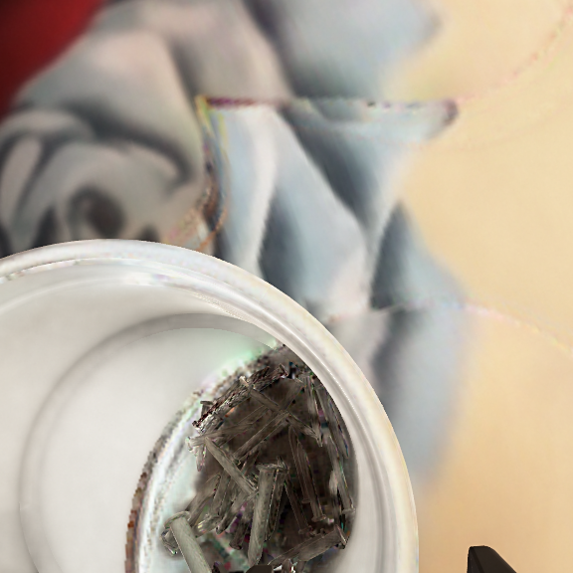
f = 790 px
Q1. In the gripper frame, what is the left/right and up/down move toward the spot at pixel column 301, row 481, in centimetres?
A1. The alignment correction needed for the spot at pixel column 301, row 481 in the gripper's own frame is 1.5 centimetres to the left and 4.7 centimetres down.

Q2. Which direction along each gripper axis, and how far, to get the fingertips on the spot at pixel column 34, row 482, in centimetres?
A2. The TCP reaches the spot at pixel column 34, row 482 after a tool-frame translation of 9.1 centimetres to the left, 5.6 centimetres down and 10.2 centimetres forward.

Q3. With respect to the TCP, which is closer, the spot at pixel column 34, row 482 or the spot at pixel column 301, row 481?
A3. Of the spot at pixel column 34, row 482 and the spot at pixel column 301, row 481, the one the claw is nearest to is the spot at pixel column 301, row 481.

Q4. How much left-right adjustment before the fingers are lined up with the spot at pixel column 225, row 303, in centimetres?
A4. For the fingers to line up with the spot at pixel column 225, row 303, the hand should shift 2.8 centimetres to the left.

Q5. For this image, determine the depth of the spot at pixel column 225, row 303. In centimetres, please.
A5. From the viewpoint of this photo, the spot at pixel column 225, row 303 is 16.2 centimetres away.

